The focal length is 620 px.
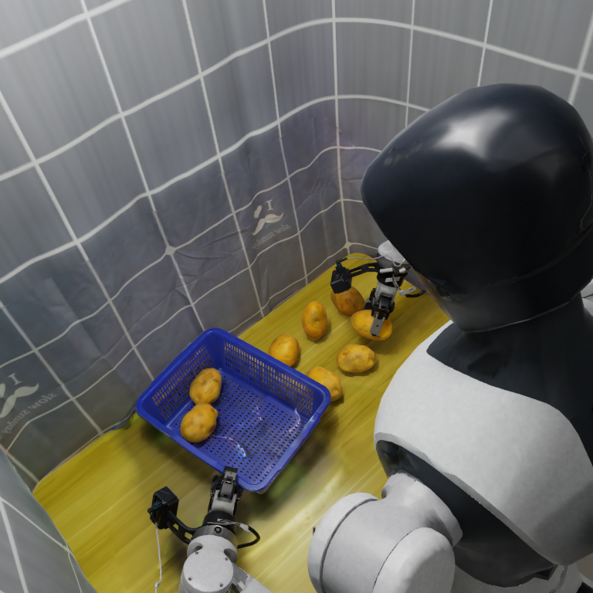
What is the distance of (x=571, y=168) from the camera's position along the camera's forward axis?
485mm

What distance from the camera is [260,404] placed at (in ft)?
4.511

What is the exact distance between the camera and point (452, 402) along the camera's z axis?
64.1 cm

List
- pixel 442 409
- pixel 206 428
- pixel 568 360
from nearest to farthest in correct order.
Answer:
pixel 568 360 < pixel 442 409 < pixel 206 428

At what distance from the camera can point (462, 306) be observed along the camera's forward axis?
595 millimetres

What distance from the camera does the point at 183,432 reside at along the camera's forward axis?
4.216 feet

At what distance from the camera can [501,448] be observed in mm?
602

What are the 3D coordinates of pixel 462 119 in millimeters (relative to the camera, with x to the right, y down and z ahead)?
(136, -145, 506)

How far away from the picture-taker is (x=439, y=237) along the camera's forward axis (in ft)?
1.795

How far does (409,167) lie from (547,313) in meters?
0.189

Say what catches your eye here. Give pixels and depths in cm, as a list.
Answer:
- blue plastic basket [144,404]: 128.4 cm
- yellow potato [311,314]: 141.6 cm

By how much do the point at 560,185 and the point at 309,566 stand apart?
0.441 m

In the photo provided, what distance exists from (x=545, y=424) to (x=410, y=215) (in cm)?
24.3

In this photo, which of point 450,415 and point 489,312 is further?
point 450,415

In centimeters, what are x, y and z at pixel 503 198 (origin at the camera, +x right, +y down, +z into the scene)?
(16.4, -7.8, 49.1)

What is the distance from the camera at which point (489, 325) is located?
23.56 inches

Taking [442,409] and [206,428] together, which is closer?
[442,409]
